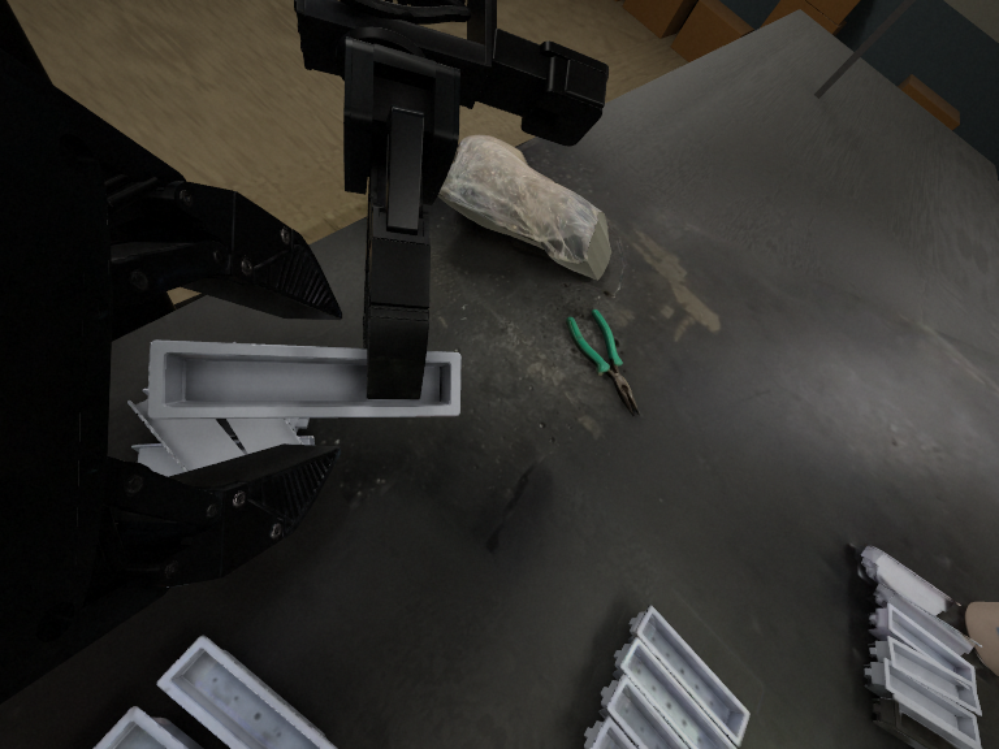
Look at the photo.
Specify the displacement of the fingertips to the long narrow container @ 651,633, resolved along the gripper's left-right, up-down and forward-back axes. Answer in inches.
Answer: right 9.0, down 10.1, forward 9.8
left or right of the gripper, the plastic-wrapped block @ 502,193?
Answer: right
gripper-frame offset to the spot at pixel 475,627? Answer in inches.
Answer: right 2.1, down 9.1, forward 8.3
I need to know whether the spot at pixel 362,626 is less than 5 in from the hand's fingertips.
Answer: no
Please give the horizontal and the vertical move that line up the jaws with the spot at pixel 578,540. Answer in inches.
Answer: right 6.4, down 7.0
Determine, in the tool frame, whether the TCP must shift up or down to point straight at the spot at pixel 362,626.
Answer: down
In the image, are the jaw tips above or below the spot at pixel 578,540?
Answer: above
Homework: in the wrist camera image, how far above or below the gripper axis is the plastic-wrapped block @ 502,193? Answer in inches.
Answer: up 9.7
